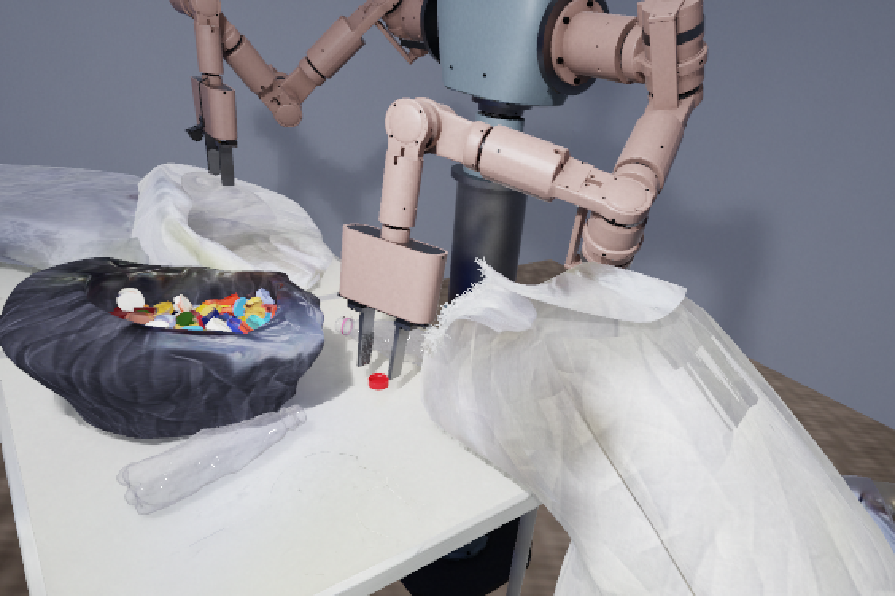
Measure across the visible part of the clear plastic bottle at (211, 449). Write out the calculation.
Real size ≈ 5.7 cm
Opposite edges: (202, 429), (224, 475)
Size in the image = √((224 − 202)² + (475 − 429)²) = 51 px
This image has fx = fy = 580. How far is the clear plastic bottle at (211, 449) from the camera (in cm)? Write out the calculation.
Depth = focal length × real size ÷ size in the image = 580 × 5.7 ÷ 51 = 64.8 cm
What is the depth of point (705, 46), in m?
0.853
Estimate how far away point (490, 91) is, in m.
1.062
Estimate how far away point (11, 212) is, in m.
1.071
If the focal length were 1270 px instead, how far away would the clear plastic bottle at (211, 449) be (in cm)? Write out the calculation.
Depth = focal length × real size ÷ size in the image = 1270 × 5.7 ÷ 51 = 141.9 cm
